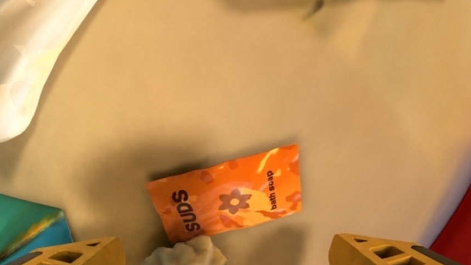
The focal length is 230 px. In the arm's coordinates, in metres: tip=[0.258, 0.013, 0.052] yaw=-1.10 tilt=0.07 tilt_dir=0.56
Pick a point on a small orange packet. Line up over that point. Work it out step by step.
Small orange packet: pixel (199, 210)
Spot straight below the gripper: (227, 209)
Gap right in the image: about -0.014 m
Gap up in the image: about -0.001 m
Image right, in the arm's axes = (cos(yaw), sin(yaw)) = (cos(-1.10), sin(-1.10)) = (0.454, -0.891)
Image up, in the arm's axes = (-sin(yaw), cos(yaw)) = (0.891, 0.454)
Move = gap right * image right + gap up * image up = -0.014 * (0.454, -0.891) + (-0.001) * (0.891, 0.454) = (-0.007, 0.012) m
Goal = tip + move = (0.258, 0.013) + (-0.007, 0.012) = (0.251, 0.025) m
Distance to move = sqrt((-0.007)^2 + 0.012^2) = 0.014 m
Lined up before moving (within 0.02 m)? 0.014 < 0.02, so yes
